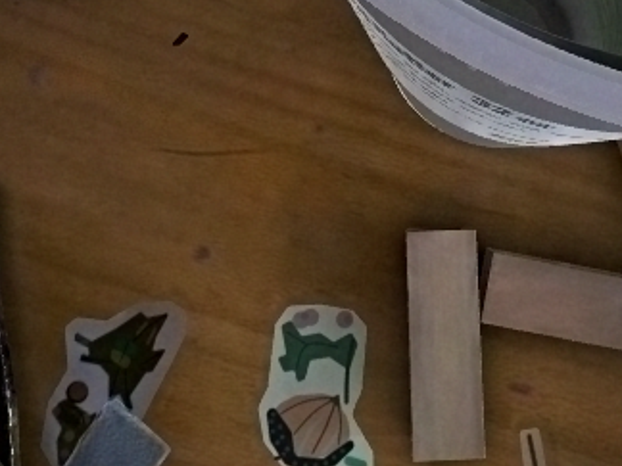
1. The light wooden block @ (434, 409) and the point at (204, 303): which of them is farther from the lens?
the point at (204, 303)
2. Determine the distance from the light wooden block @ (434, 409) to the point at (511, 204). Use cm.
7.6 cm
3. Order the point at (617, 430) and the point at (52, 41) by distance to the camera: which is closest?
the point at (617, 430)
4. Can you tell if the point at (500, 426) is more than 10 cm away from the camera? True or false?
true
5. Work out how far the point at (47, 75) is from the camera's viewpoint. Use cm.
19.4 cm
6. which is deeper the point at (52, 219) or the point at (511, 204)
the point at (52, 219)
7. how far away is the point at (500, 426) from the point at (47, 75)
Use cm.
21.5 cm
